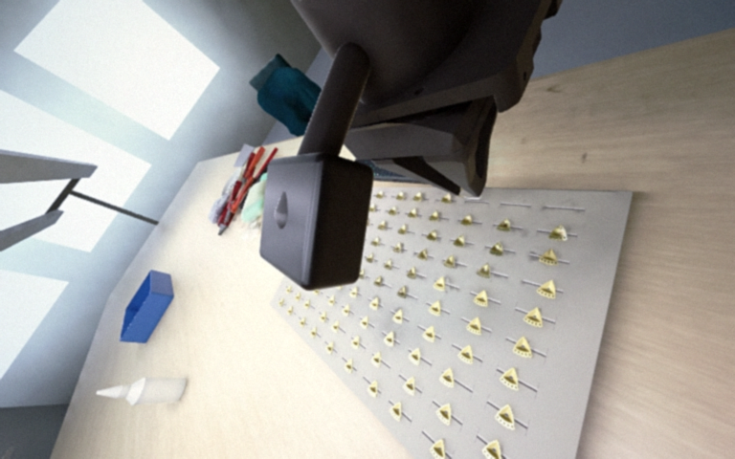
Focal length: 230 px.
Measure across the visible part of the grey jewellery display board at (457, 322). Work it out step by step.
Physical size ≈ 27.6 cm
Edge pixels: (283, 319), (604, 326)
Size in pixels = √((604 − 283)² + (326 − 319)²) = 321 px
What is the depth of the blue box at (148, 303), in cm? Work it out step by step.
Physical size ≈ 22.9 cm
Edge pixels: (126, 342), (167, 273)
Size in pixels = √((167 − 126)² + (342 − 273)²) = 80 px
Distance from the camera = focal length × physical size ÷ size in pixels = 230 × 22.9 ÷ 80 = 65.8 cm
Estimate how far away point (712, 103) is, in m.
0.138
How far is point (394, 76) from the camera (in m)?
0.087
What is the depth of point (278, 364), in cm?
27.3
